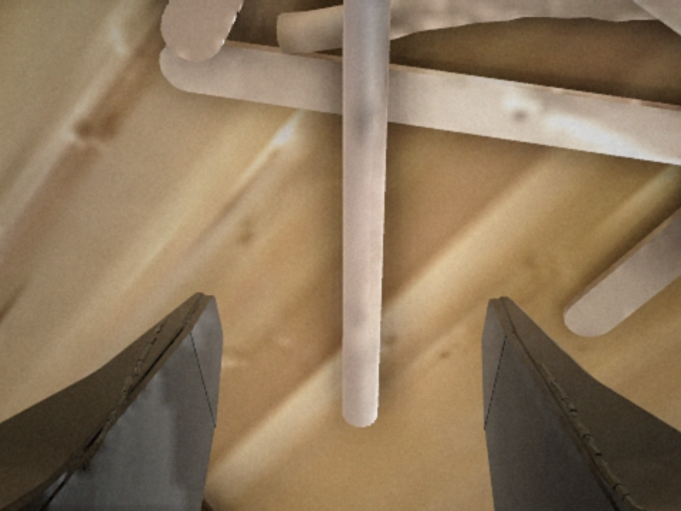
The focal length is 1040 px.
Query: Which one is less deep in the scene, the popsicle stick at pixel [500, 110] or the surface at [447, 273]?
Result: The popsicle stick at pixel [500, 110].
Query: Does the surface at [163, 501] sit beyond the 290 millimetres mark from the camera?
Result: No.
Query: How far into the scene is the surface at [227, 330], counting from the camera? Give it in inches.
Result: About 8.2 inches.
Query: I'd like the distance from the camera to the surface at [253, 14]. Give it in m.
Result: About 0.168 metres.
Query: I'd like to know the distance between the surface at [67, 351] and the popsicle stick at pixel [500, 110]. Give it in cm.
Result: About 10.4 centimetres.
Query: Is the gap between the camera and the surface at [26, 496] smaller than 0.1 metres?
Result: Yes.
